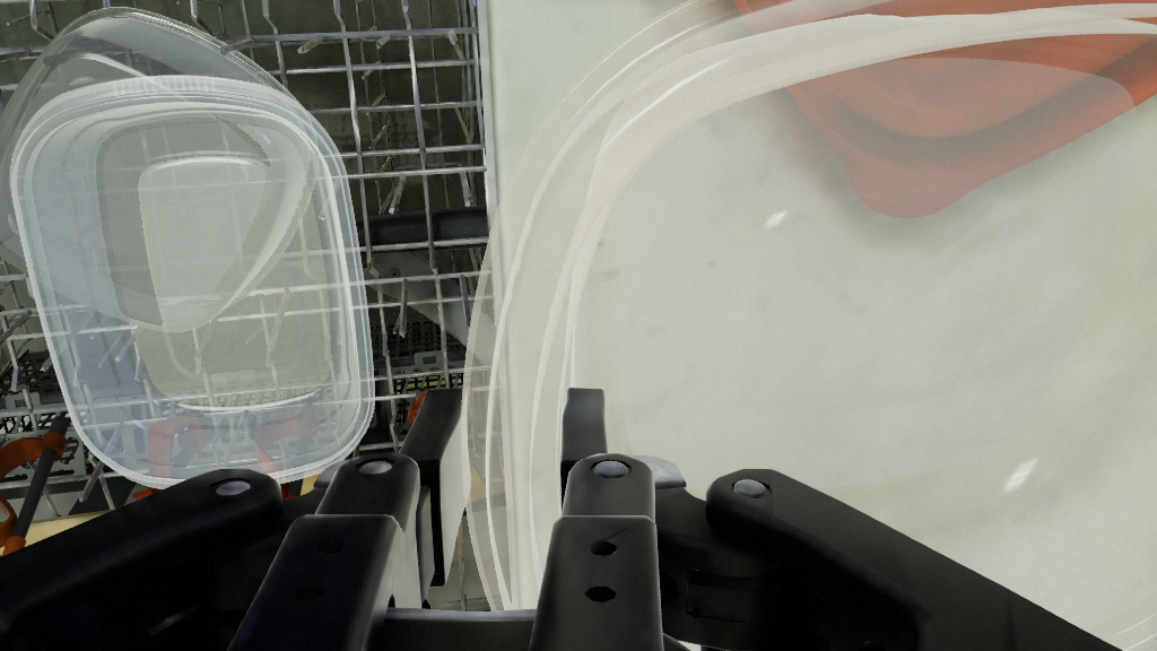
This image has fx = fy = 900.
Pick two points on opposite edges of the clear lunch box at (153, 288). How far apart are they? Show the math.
Actual size ≈ 15.9 cm
Edge pixels: (37, 308), (360, 254)
Size in pixels = √((360 - 37)² + (308 - 254)²) = 327 px
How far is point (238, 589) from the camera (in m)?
0.118
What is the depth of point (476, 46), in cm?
57.8
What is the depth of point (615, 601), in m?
0.086
